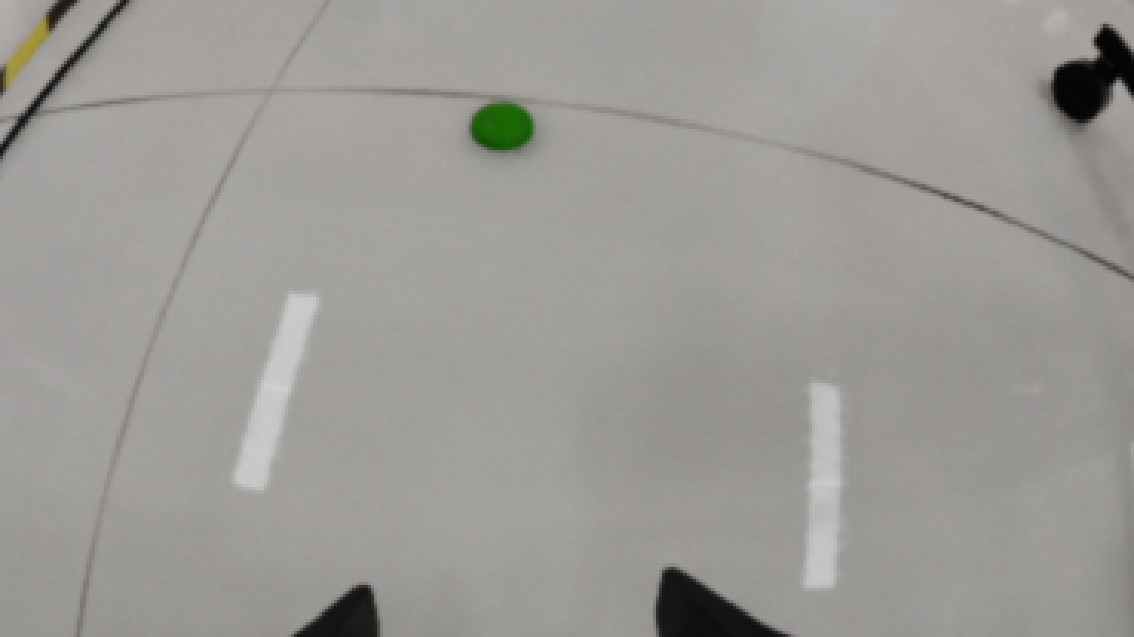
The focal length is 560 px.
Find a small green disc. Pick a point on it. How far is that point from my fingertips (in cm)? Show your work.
Where the fingertips would meet: at (516, 603), depth ≈ 10.8 cm
Small green disc: at (501, 133), depth ≈ 23.9 cm
Forward = object depth - fingertip depth = 23.9 - 10.8 = 13.1 cm
Right of the fingertips ≈ -0.1 cm
Down from the fingertips ≈ -15.1 cm
Straight-line distance = sqrt(forward^2 + right^2 + down^2) = sqrt(13.1^2 + (-0.1)^2 + (-15.1)^2) = 20.0 cm
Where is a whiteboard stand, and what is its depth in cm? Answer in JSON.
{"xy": [1065, 93], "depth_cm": 26.2}
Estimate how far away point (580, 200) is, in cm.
23.3
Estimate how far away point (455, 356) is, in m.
0.207
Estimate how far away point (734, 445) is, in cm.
19.0
